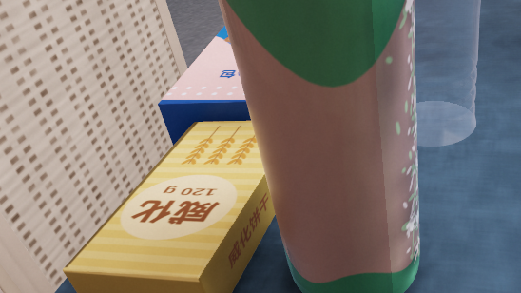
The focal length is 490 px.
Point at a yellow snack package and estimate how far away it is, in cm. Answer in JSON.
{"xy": [203, 242], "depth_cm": 21.9}
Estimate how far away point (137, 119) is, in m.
0.794
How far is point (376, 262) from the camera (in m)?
0.191
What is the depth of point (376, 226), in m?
0.181
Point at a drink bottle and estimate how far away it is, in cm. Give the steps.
Location: (305, 39)
Endpoints: (223, 20), (414, 17)
Span in pixels = √((414 − 223)² + (20 − 17)²) = 191 px
Real span ≈ 5.8 cm
Depth = focal length × real span ÷ span in pixels = 490 × 5.8 ÷ 191 = 14.9 cm
